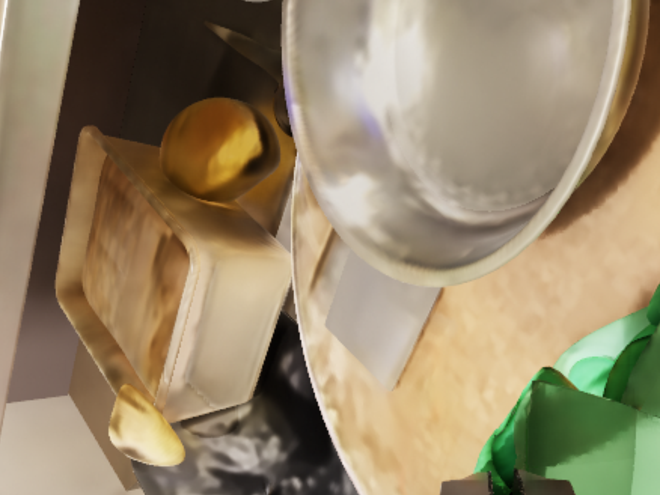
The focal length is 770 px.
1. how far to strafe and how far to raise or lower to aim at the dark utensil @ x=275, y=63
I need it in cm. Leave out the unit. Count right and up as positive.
-15.8, +20.3
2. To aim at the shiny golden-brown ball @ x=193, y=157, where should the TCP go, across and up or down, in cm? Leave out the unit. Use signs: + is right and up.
-21.6, +13.4
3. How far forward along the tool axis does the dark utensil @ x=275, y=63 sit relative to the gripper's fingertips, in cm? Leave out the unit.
34.4
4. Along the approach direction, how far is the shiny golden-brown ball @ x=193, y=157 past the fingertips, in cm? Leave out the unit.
32.6
